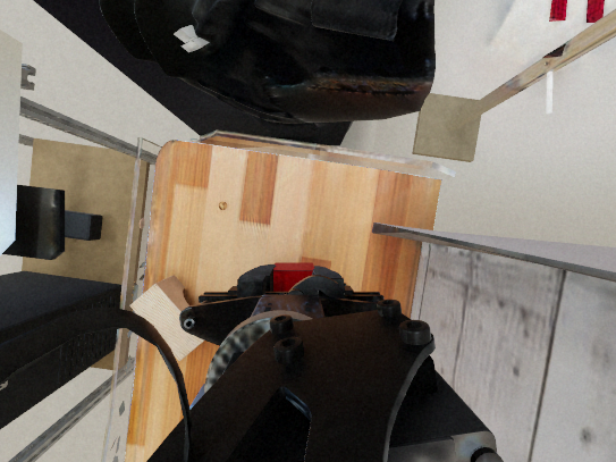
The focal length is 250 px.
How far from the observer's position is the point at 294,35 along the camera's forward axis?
258mm

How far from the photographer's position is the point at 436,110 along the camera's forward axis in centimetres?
73.9

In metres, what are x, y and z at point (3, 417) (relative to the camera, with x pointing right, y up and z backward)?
(-0.460, -0.281, -0.357)

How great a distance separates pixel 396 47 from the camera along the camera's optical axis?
285 millimetres

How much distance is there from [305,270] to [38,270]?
78.4 centimetres

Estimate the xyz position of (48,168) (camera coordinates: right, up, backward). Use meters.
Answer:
(-0.625, 0.149, -0.567)

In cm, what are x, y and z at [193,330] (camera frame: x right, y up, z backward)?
(-5.3, -4.6, -11.2)

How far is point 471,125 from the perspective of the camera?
744 millimetres

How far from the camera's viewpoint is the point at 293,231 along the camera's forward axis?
224 millimetres

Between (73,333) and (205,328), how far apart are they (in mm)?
101

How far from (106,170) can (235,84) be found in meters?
0.44

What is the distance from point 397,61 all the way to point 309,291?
0.33 m

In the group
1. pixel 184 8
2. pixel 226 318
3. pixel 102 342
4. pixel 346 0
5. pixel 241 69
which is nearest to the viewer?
pixel 226 318

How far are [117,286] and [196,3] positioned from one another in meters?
0.59

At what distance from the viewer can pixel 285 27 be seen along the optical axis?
0.25 meters

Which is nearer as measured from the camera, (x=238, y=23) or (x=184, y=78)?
(x=238, y=23)

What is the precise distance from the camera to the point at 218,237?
0.22 metres

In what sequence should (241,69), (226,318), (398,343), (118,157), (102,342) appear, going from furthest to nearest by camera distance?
1. (118,157)
2. (102,342)
3. (241,69)
4. (226,318)
5. (398,343)

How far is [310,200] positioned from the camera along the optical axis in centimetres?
22.3

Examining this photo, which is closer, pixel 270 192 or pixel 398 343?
pixel 398 343

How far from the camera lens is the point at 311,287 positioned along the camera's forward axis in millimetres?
121

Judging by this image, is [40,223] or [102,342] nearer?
[40,223]

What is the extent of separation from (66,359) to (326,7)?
2.240 ft
